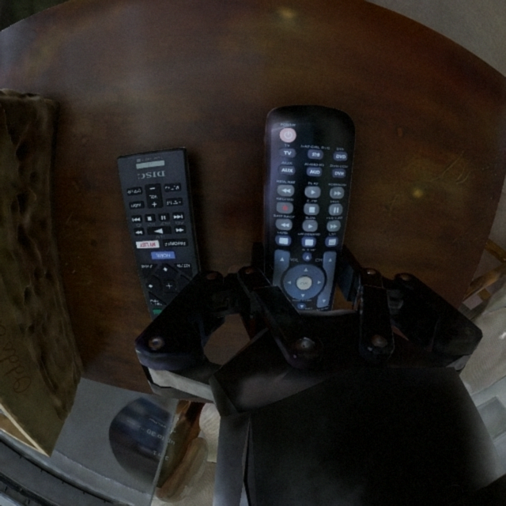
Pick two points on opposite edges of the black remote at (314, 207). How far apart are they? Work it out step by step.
Physical size ≈ 4.9 cm
Endpoints: (261, 203), (347, 210)
Size in the image = sqrt((347 - 261)^2 + (210 - 203)^2) = 86 px
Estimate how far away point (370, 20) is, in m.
0.11
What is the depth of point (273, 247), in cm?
15.0
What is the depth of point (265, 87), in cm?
13.8
